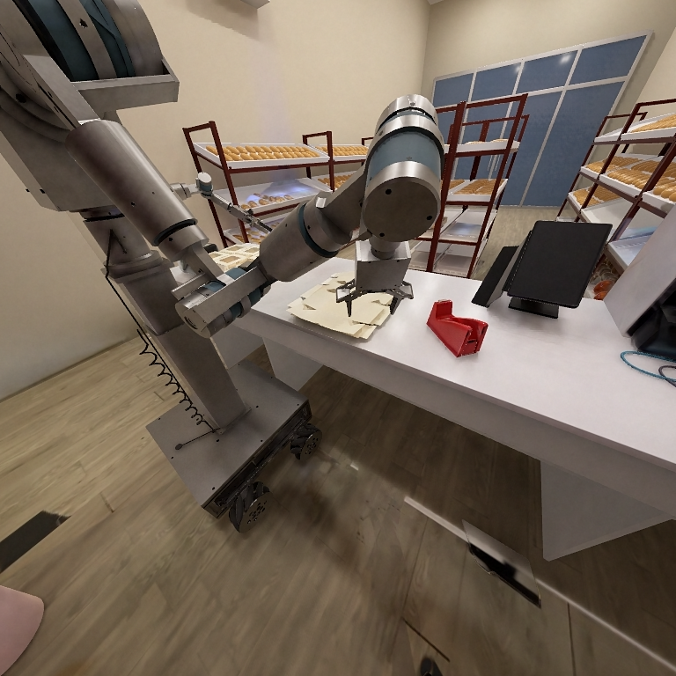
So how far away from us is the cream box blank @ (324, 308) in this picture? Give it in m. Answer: 0.819
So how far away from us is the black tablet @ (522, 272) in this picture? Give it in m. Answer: 0.670
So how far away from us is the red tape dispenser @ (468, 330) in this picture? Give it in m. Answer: 0.564
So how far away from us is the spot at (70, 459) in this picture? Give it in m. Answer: 1.337
